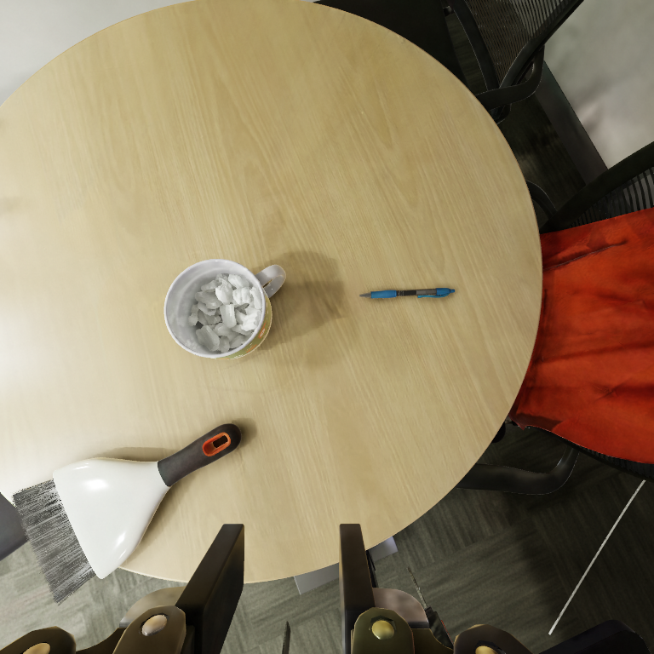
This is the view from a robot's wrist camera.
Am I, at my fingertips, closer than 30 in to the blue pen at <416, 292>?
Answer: Yes
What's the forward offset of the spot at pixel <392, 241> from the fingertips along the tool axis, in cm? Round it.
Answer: 36 cm more.
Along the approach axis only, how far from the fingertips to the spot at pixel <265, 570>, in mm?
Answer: 318 mm forward.
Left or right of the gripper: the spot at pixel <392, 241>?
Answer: The spot at pixel <392, 241>? right.
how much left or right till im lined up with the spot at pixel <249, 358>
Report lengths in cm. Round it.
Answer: 10 cm to the left or so.
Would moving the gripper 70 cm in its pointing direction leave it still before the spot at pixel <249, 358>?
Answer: No
